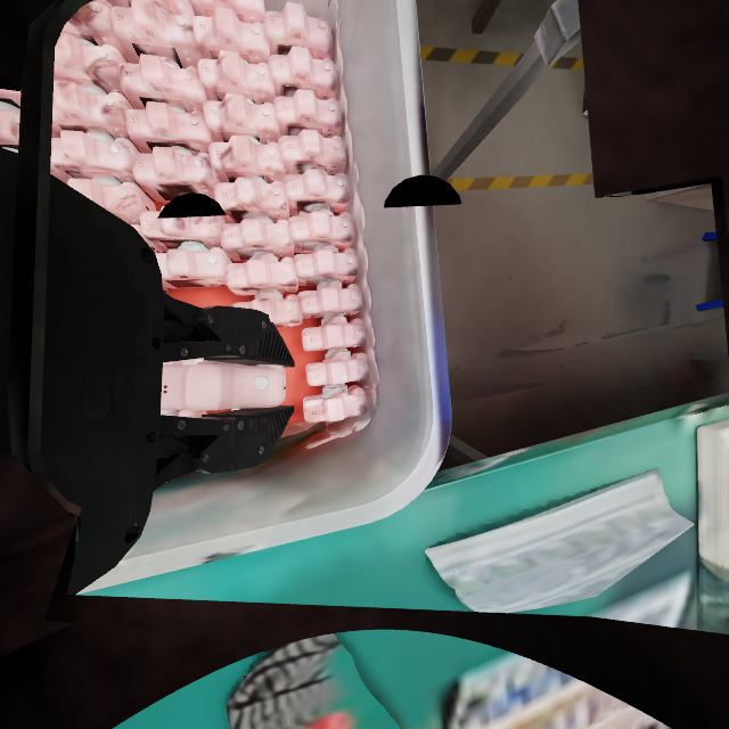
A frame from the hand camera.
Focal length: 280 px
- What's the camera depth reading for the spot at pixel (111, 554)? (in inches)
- approx. 2.4 in
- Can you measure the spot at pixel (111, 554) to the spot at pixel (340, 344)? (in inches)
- approx. 11.1 in
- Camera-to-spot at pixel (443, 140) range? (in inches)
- approx. 41.9 in
